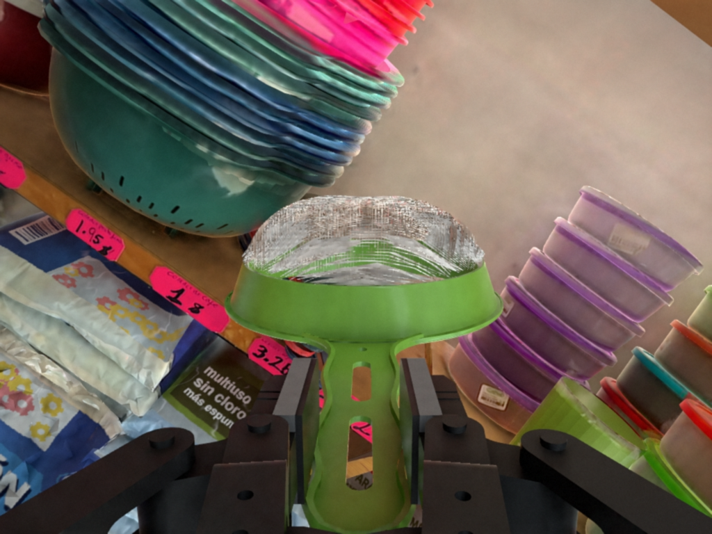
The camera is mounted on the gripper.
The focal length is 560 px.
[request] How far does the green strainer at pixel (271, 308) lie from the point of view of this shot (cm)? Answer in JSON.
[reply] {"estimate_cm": 25.3}
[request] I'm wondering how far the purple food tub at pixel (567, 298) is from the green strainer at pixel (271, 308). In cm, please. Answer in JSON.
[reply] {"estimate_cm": 34.0}
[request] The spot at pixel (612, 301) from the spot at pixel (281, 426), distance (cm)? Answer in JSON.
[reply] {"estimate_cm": 45.3}
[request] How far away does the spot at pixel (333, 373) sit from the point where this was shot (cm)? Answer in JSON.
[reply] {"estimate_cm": 20.4}
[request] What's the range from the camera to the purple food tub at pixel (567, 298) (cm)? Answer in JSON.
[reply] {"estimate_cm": 50.3}
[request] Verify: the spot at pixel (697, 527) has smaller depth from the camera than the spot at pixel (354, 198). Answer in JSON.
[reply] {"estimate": true}
